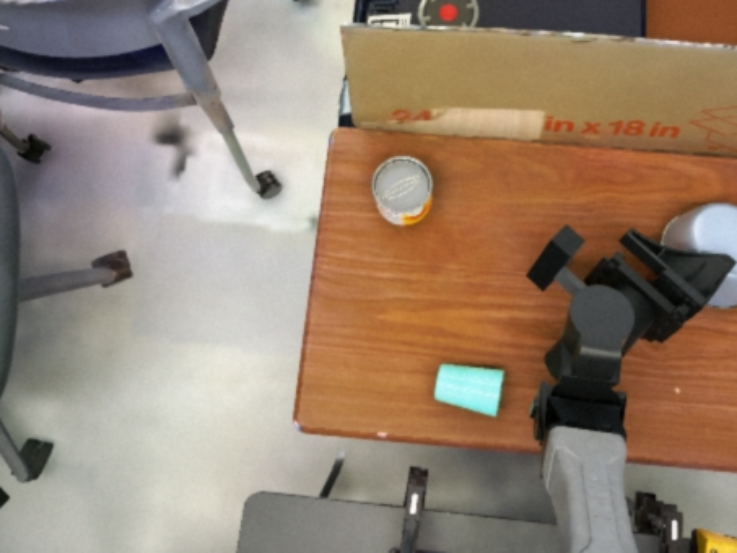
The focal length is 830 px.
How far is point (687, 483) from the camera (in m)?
1.594
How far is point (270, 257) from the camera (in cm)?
171.6
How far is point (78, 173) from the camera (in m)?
1.767
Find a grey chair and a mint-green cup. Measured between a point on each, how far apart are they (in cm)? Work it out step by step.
Grey chair: pixel (59, 46), depth ≈ 119.4 cm
Mint-green cup: pixel (480, 381), depth ≈ 85.8 cm
Gap across the image ≈ 71.4 cm
Depth gap = 119.4 − 85.8 = 33.6 cm
Straight-line distance = √(gap across the image² + depth gap²) = √(71.4² + 33.6²) = 78.9 cm
